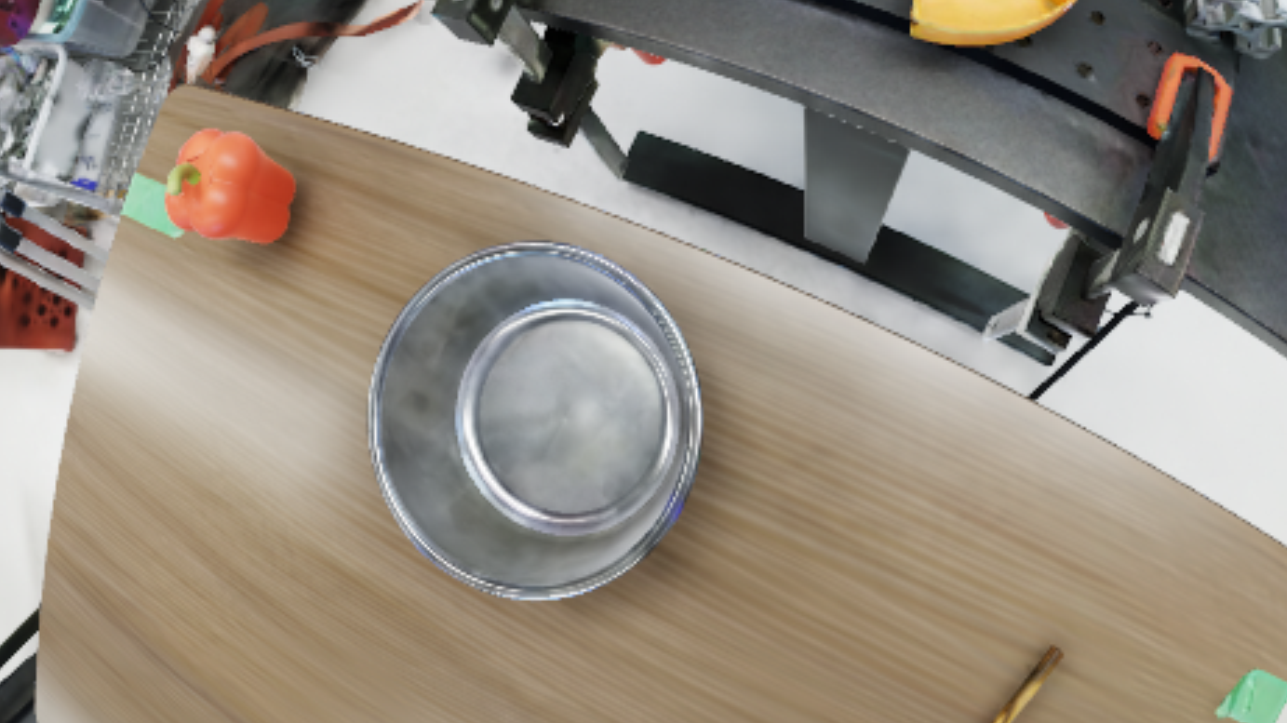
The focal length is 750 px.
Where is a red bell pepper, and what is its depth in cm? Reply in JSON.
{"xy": [213, 202], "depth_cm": 26.2}
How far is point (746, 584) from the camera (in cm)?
27.9
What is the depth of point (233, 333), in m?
0.329
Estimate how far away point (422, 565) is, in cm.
31.1
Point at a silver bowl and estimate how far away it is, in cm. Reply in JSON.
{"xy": [509, 367], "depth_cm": 29.4}
